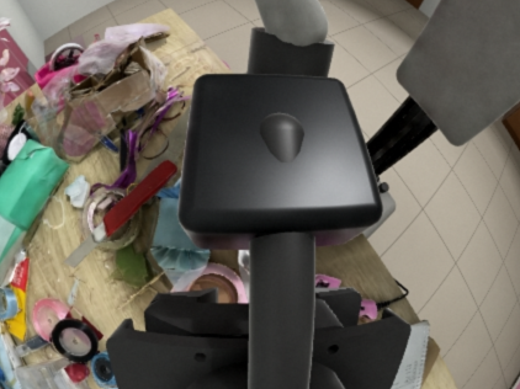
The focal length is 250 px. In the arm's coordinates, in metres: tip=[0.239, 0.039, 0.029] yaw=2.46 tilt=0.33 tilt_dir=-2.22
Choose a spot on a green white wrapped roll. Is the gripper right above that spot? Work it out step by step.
Green white wrapped roll: at (11, 219)
Going straight down, the gripper lands at: (246, 288)
Offset right in the image ≈ -0.339 m
Offset up in the image ≈ 0.045 m
Image right, in the arm's axes = (cos(yaw), sin(yaw)) = (cos(2.46), sin(2.46)) = (-0.777, 0.630)
Image up, in the arm's axes = (-sin(yaw), cos(yaw)) = (-0.630, -0.777)
Move = offset right · image right + offset up · image up = -0.339 · (-0.777, 0.630) + 0.045 · (-0.630, -0.777) = (0.235, -0.249) m
New position = tip + move = (0.239, 0.039) + (0.235, -0.249) = (0.474, -0.210) m
Distance to move = √(0.235² + (-0.249)²) = 0.342 m
Lined up (within 0.02 m)? 0.342 ≥ 0.02, so no
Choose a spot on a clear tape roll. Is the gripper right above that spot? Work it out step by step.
Clear tape roll: at (97, 193)
Going straight down, the gripper lands at: (246, 288)
Offset right in the image ≈ -0.219 m
Offset up in the image ≈ 0.111 m
Image right, in the arm's axes = (cos(yaw), sin(yaw)) = (cos(2.46), sin(2.46)) = (-0.777, 0.630)
Image up, in the arm's axes = (-sin(yaw), cos(yaw)) = (-0.630, -0.777)
Move = offset right · image right + offset up · image up = -0.219 · (-0.777, 0.630) + 0.111 · (-0.630, -0.777) = (0.100, -0.224) m
New position = tip + move = (0.239, 0.039) + (0.100, -0.224) = (0.339, -0.185) m
Distance to move = √(0.100² + (-0.224)²) = 0.245 m
Lined up (within 0.02 m)? 0.245 ≥ 0.02, so no
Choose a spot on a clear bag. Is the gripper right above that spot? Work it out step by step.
Clear bag: at (70, 132)
Going straight down, the gripper lands at: (246, 288)
Offset right in the image ≈ -0.272 m
Offset up in the image ≈ 0.198 m
Image right, in the arm's axes = (cos(yaw), sin(yaw)) = (cos(2.46), sin(2.46)) = (-0.777, 0.630)
Image up, in the arm's axes = (-sin(yaw), cos(yaw)) = (-0.630, -0.777)
Move = offset right · image right + offset up · image up = -0.272 · (-0.777, 0.630) + 0.198 · (-0.630, -0.777) = (0.087, -0.325) m
New position = tip + move = (0.239, 0.039) + (0.087, -0.325) = (0.326, -0.286) m
Distance to move = √(0.087² + (-0.325)²) = 0.336 m
Lined up (within 0.02 m)? 0.336 ≥ 0.02, so no
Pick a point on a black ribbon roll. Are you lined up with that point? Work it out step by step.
Black ribbon roll: at (74, 328)
Going straight down, the gripper lands at: (246, 288)
Offset right in the image ≈ -0.235 m
Offset up in the image ≈ -0.095 m
Image right, in the arm's axes = (cos(yaw), sin(yaw)) = (cos(2.46), sin(2.46)) = (-0.777, 0.630)
Image up, in the arm's axes = (-sin(yaw), cos(yaw)) = (-0.630, -0.777)
Move = offset right · image right + offset up · image up = -0.235 · (-0.777, 0.630) + (-0.095) · (-0.630, -0.777) = (0.242, -0.074) m
New position = tip + move = (0.239, 0.039) + (0.242, -0.074) = (0.481, -0.035) m
Distance to move = √(0.242² + (-0.074)²) = 0.253 m
Lined up (within 0.02 m)? 0.253 ≥ 0.02, so no
